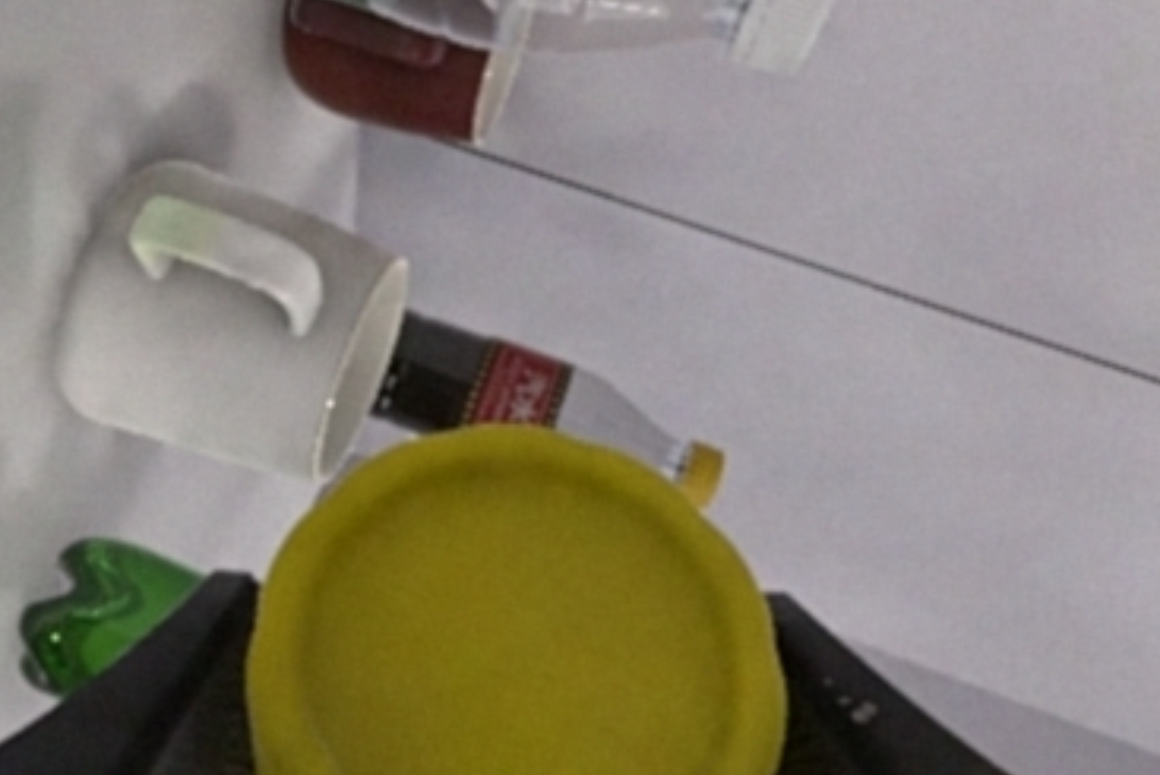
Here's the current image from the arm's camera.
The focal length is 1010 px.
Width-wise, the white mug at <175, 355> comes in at 8.5 centimeters.
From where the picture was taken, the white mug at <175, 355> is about 30.5 centimeters away.
